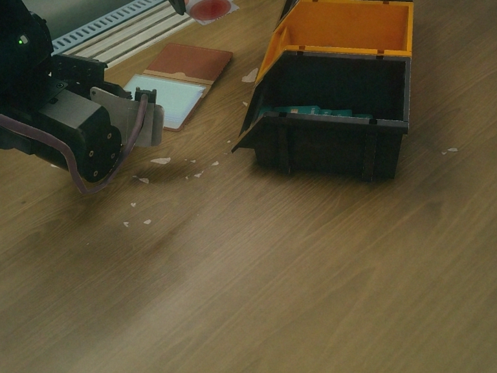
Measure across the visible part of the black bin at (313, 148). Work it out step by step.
Real span ~ 13.4 cm
Edges: (318, 171), (324, 52)
Span in pixels = sqrt((324 - 318)**2 + (171 - 52)**2) = 119 px
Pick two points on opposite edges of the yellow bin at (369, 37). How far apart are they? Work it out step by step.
Real span ~ 18.2 cm
Edges: (269, 43), (412, 20)
Span in pixels = sqrt((412 - 269)**2 + (43 - 20)**2) = 145 px
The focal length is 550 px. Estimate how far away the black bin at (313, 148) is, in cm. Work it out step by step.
Depth = focal length * real span / span in pixels = 550 * 13.4 / 119 = 61.9 cm
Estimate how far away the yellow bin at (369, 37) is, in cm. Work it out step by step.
Depth = focal length * real span / span in pixels = 550 * 18.2 / 145 = 69.0 cm
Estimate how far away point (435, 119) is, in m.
0.65
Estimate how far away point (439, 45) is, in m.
0.75
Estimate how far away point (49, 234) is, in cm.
56.8
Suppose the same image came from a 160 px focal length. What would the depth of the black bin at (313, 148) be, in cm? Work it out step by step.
Depth = focal length * real span / span in pixels = 160 * 13.4 / 119 = 18.0 cm
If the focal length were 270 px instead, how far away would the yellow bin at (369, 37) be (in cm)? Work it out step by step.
Depth = focal length * real span / span in pixels = 270 * 18.2 / 145 = 33.9 cm
